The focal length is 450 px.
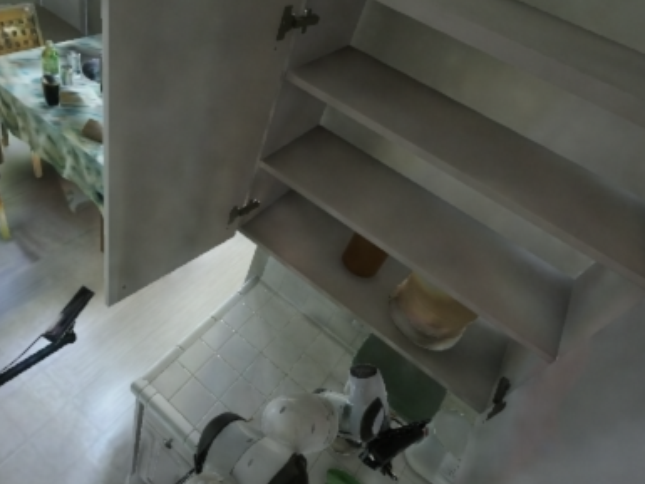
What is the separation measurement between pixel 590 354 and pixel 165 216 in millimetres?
807

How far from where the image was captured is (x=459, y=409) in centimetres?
157.2

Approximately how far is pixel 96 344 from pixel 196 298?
0.621 metres

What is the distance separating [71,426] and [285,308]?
1.216m

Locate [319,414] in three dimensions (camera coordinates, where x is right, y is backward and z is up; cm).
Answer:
(-1.4, -87.7, -32.2)

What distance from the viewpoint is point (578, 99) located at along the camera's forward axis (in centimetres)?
95.3

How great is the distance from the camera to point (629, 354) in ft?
2.398

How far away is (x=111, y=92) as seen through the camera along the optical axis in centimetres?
58.7

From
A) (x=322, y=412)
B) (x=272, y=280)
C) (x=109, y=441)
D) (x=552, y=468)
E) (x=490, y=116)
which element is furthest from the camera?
(x=109, y=441)

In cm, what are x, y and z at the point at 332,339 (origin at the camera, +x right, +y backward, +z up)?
(2.4, -170.9, -35.4)

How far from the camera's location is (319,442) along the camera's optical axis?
2.872 feet

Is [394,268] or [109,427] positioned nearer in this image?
[394,268]

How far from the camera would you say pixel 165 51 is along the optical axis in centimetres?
61.4

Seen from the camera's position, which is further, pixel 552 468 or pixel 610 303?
pixel 610 303

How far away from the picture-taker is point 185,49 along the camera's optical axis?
0.643 metres

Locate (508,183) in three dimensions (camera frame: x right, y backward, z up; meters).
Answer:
(0.332, -0.870, 0.111)

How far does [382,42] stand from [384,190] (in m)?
0.356

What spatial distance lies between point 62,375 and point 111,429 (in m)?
0.370

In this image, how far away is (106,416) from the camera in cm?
207.9

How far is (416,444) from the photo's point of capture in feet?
4.782

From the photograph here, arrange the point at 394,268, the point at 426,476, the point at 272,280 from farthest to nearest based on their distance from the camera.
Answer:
the point at 272,280, the point at 426,476, the point at 394,268

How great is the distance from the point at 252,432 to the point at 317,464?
2.197 ft

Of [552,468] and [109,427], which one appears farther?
[109,427]
